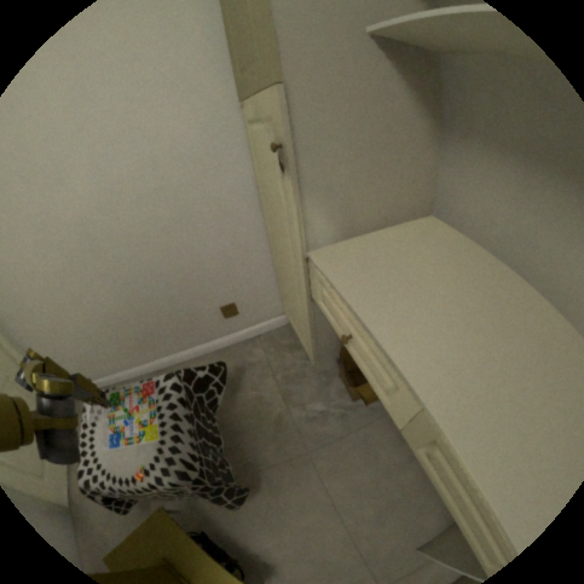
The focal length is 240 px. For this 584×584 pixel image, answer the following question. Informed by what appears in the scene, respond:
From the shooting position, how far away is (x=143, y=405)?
0.663 meters

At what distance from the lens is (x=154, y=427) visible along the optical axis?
60.4 centimetres

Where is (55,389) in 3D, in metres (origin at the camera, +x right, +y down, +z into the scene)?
(-0.369, 0.153, 0.221)

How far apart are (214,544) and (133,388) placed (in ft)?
2.357

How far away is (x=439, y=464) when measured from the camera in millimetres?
321

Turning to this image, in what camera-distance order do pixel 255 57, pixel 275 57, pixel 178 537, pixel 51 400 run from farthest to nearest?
pixel 178 537
pixel 255 57
pixel 275 57
pixel 51 400

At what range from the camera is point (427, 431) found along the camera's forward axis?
0.351 metres

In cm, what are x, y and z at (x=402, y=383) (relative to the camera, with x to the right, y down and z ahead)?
(21.3, 17.8, 41.0)

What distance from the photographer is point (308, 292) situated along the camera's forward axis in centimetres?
81.1

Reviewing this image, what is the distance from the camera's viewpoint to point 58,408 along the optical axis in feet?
0.705

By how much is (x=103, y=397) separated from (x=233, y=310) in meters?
0.833

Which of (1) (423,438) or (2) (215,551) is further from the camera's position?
(2) (215,551)

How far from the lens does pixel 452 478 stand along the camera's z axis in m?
0.283

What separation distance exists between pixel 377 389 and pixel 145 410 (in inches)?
29.14

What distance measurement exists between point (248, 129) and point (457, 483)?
114.9 centimetres

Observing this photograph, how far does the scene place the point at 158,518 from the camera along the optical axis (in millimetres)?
517

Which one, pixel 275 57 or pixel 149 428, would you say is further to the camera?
pixel 149 428
